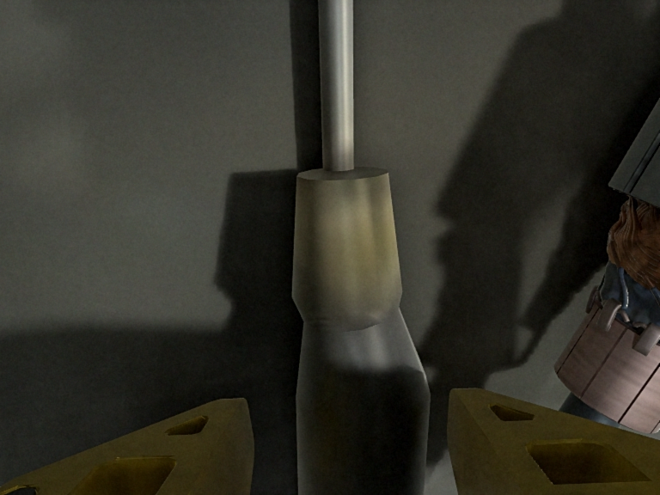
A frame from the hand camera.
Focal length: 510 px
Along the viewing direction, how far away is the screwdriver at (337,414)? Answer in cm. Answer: 8.7
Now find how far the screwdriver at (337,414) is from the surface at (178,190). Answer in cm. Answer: 4.8
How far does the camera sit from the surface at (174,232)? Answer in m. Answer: 0.095
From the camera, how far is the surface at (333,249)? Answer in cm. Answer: 8.1
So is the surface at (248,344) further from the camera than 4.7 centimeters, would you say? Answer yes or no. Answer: Yes.
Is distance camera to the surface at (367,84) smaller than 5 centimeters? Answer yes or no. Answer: No.
